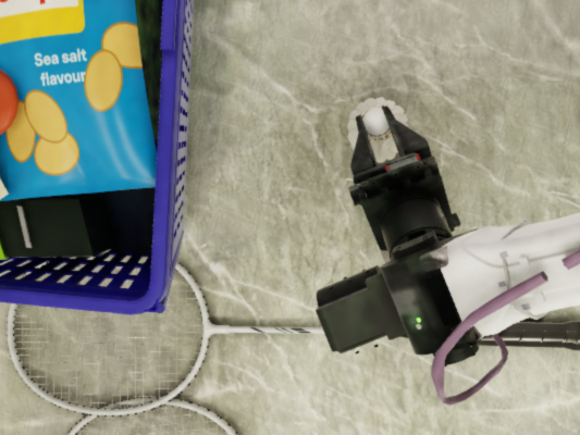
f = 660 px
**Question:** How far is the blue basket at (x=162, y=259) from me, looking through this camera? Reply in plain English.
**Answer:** Estimated at 54.6 cm.

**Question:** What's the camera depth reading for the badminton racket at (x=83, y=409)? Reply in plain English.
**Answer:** Estimated at 77.1 cm.

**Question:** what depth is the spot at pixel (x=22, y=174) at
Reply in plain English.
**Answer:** 55.5 cm or so.

